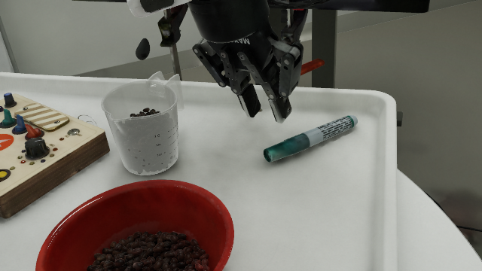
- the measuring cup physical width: 76 millimetres
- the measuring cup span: 110 millimetres
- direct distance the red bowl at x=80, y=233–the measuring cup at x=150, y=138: 136 millimetres
